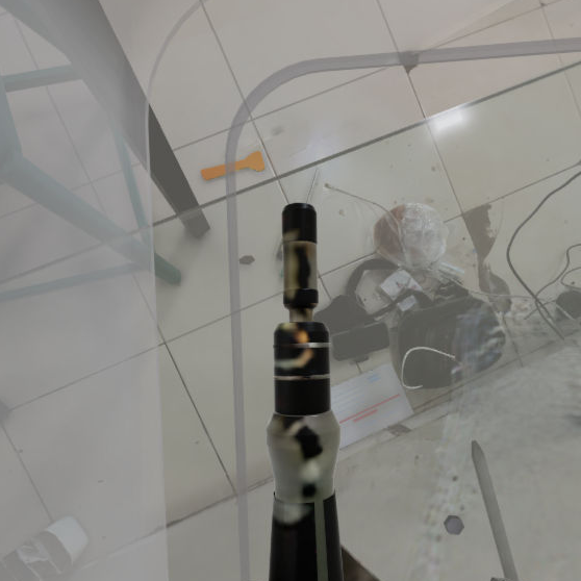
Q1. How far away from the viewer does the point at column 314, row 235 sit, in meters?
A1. 0.088 m

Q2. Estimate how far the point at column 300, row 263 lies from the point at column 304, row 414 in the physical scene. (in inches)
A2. 1.2 in

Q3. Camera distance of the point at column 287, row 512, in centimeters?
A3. 7.5 cm

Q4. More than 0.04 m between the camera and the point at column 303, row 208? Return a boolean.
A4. true

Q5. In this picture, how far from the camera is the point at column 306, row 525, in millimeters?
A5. 73 mm

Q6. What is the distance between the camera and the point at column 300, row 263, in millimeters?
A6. 85 mm

